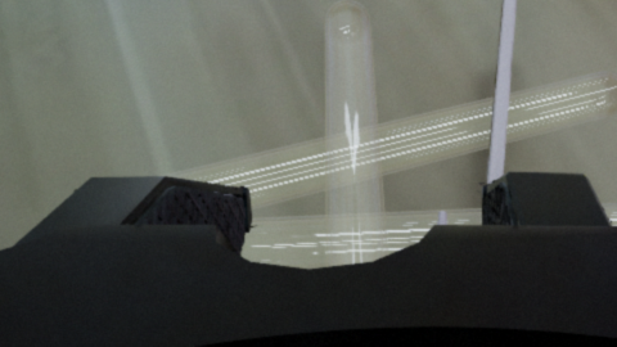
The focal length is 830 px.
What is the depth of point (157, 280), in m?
0.02
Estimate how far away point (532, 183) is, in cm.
7.1
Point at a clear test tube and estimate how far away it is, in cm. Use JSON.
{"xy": [347, 197], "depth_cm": 19.5}
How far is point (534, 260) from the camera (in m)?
0.02
